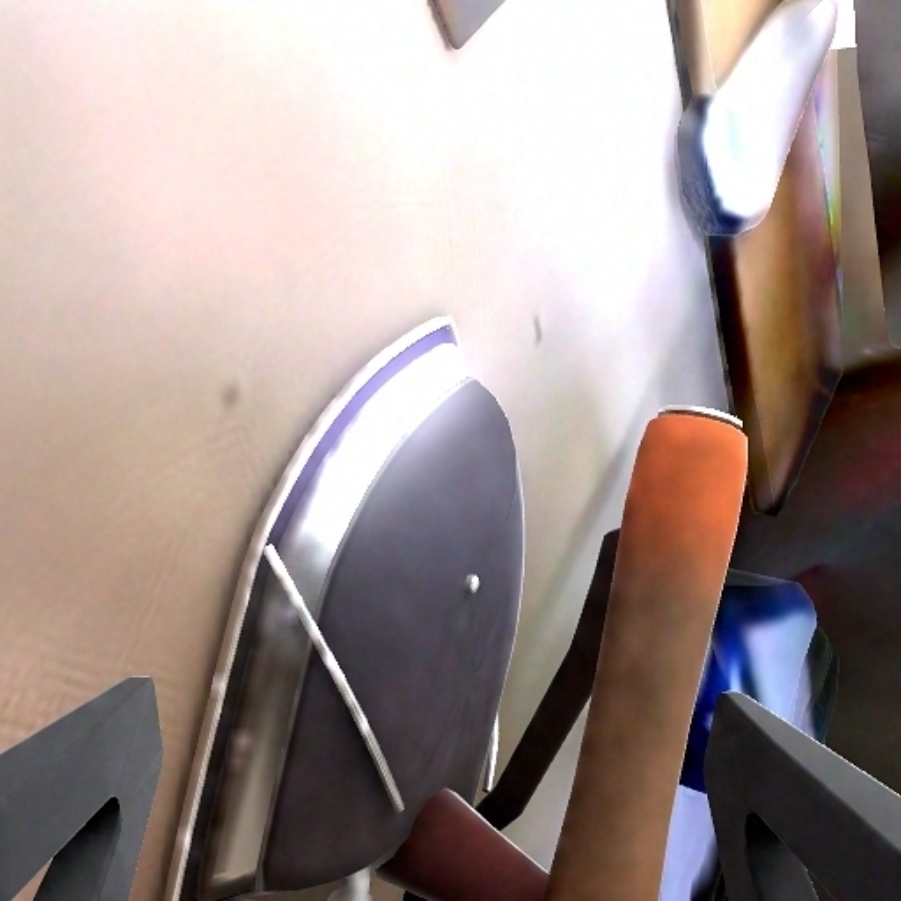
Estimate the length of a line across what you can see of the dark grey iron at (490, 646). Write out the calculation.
Real span ≈ 15.0 cm
Edge pixels: (236, 593), (698, 690)
Span in the image = √((698 − 236)² + (690 − 593)²) = 472 px
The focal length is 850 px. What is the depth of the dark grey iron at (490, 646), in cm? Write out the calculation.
Depth = focal length × real span / span in the image = 850 × 15.0 / 472 = 27.0 cm
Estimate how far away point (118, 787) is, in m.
0.097
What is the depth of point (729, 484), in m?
0.268
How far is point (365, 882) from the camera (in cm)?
28.0
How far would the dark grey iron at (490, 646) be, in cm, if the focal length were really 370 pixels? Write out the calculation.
Depth = focal length × real span / span in the image = 370 × 15.0 / 472 = 11.8 cm
